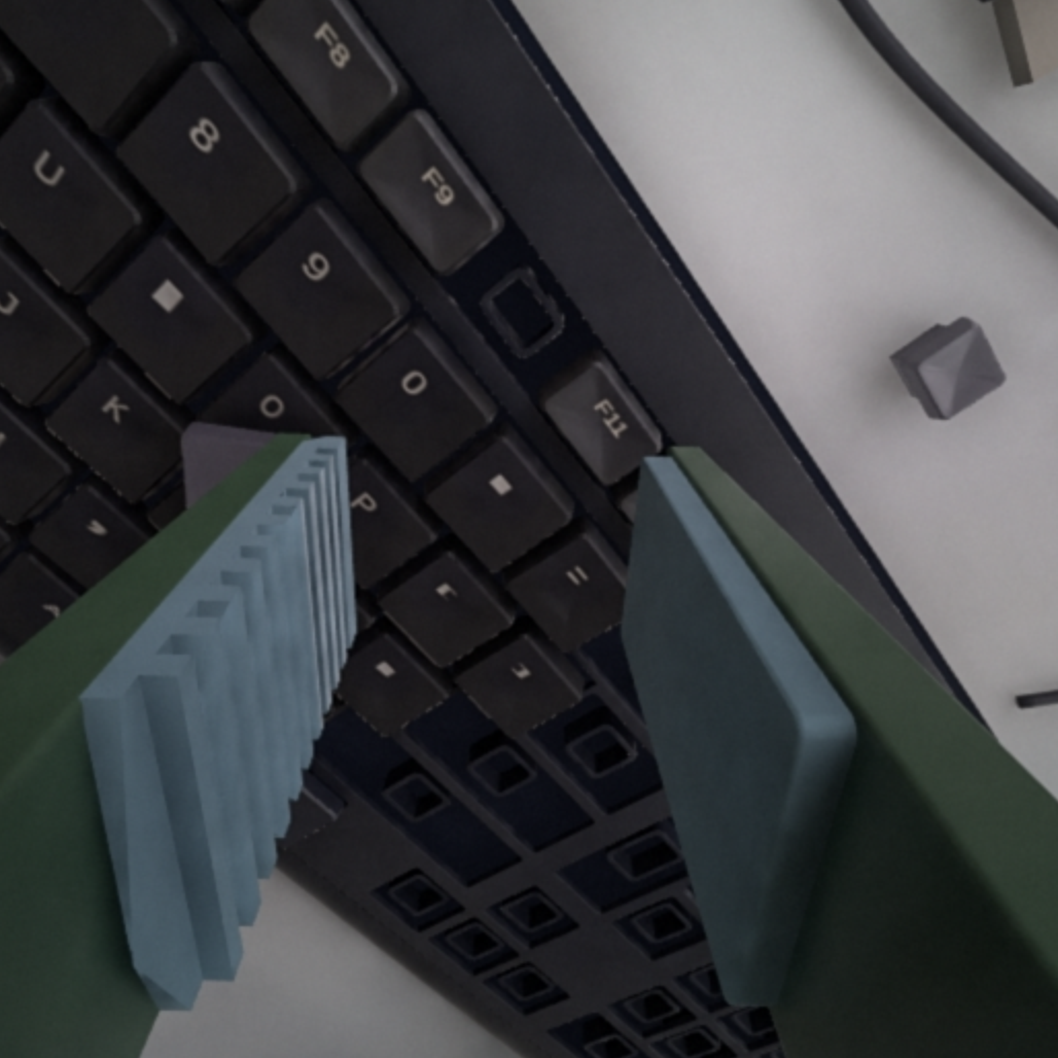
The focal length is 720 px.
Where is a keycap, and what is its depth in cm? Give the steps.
Pixel: (951, 350)
Edges: (910, 393), (988, 341)
Apparent span = √((988 - 910)² + (393 - 341)²) = 94 px
Actual span ≈ 1.5 cm
Depth = focal length × actual span / apparent span = 720 × 1.5 / 94 = 11.5 cm
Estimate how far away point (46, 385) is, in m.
0.104
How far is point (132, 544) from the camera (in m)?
0.116
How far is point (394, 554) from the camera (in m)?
0.113
